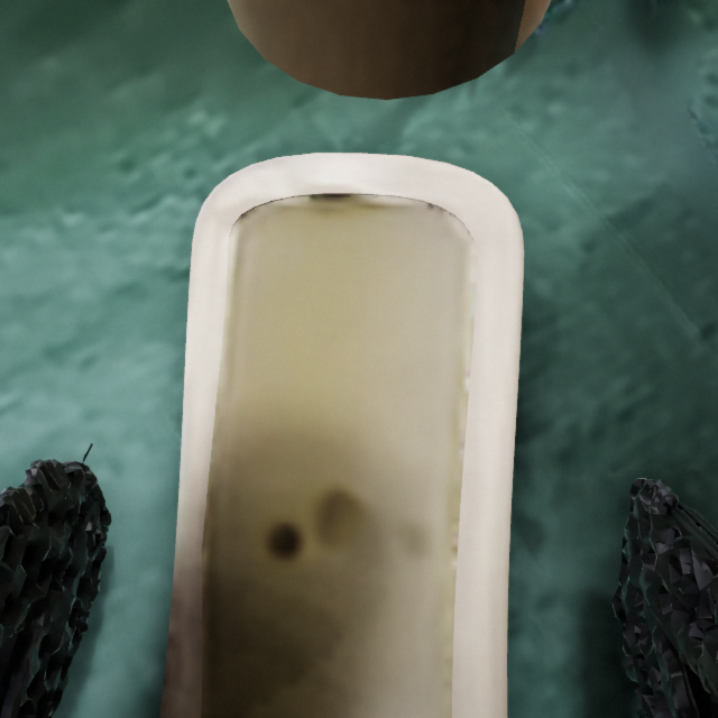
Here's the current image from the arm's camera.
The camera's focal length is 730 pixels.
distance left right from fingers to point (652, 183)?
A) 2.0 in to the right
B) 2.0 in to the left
A
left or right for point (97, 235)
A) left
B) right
A
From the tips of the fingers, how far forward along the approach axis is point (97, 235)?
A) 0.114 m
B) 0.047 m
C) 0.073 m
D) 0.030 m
B
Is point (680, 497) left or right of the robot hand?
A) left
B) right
B
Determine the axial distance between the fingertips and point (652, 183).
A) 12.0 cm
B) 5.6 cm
B
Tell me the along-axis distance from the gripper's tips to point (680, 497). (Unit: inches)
0.5 in
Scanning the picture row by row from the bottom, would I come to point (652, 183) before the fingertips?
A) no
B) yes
A
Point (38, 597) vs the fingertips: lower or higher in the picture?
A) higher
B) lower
B
